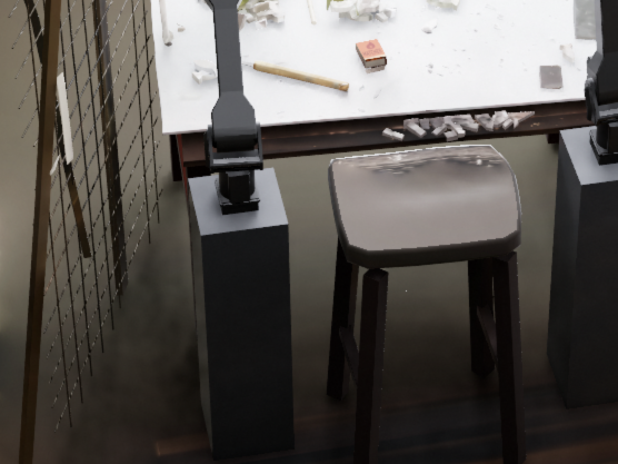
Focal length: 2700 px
| the stool at pixel (468, 220) camera range | 429 cm |
| distance from camera to the spot at (559, 314) | 463 cm |
| the spot at (512, 365) z distance from camera | 443 cm |
| distance camera to the spot at (207, 372) | 449 cm |
| the spot at (210, 435) camera distance | 460 cm |
| distance from camera to the spot at (387, 132) | 447 cm |
